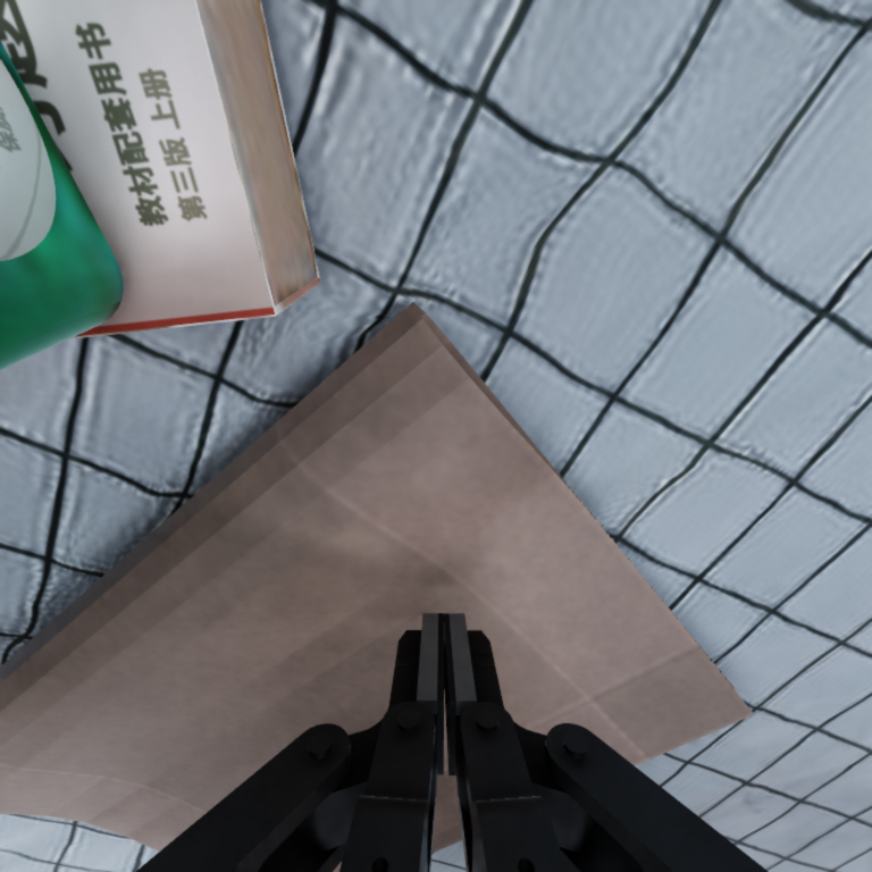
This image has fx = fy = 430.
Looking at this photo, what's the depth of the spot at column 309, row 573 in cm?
Around 13.9 centimeters
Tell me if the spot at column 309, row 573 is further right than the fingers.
No
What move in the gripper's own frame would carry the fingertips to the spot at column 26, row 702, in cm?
Left: 15.4 centimeters, down: 3.5 centimeters and forward: 1.7 centimeters
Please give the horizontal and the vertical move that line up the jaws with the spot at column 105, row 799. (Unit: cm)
Left: 16.5 centimeters and down: 12.5 centimeters
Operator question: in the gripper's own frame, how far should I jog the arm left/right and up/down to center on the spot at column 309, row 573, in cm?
Left: 4.4 centimeters and up: 2.1 centimeters
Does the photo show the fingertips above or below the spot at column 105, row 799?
Above
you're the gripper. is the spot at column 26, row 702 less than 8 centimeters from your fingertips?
No
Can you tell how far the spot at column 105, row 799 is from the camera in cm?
Around 21.0 centimeters
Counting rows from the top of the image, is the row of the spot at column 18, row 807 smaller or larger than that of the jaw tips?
Larger
